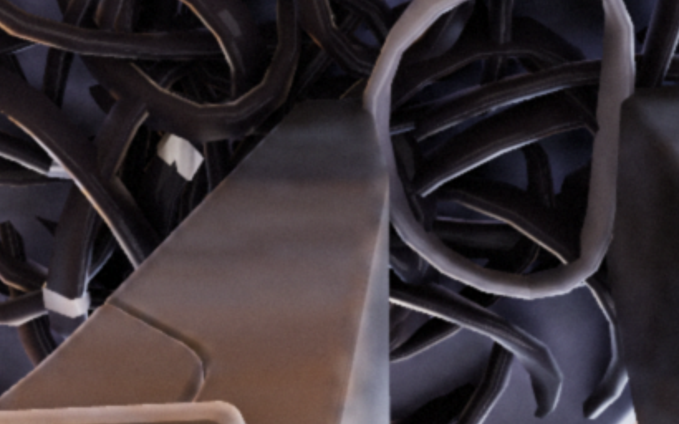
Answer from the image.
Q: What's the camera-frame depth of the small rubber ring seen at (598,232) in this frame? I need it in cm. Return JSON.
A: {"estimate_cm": 11.4}
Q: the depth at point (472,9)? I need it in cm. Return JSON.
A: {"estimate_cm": 11.1}
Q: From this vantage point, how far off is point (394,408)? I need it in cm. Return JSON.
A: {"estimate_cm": 12.4}
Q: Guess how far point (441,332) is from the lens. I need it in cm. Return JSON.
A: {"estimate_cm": 12.1}
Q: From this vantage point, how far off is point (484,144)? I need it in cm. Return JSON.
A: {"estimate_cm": 11.3}
